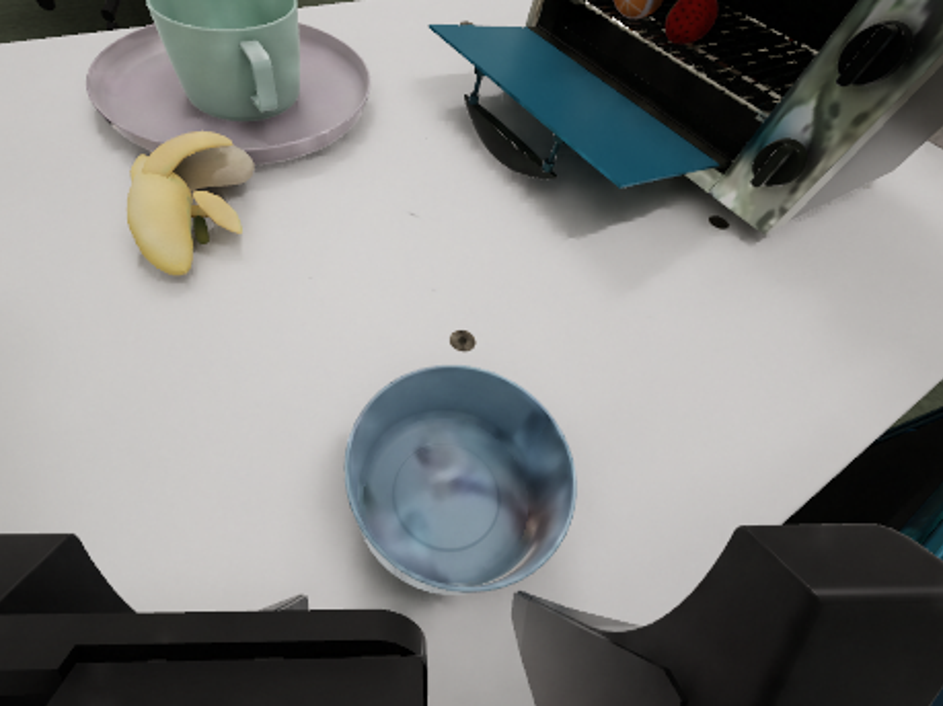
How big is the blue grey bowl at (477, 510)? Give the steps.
Real span: about 11.4 cm
Edge pixels: (407, 373), (513, 584)
Span in pixels = sqrt((513 - 407)^2 + (584 - 373)^2) = 236 px
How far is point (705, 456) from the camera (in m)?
0.293
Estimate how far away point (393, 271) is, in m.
0.354
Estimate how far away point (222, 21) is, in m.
0.450
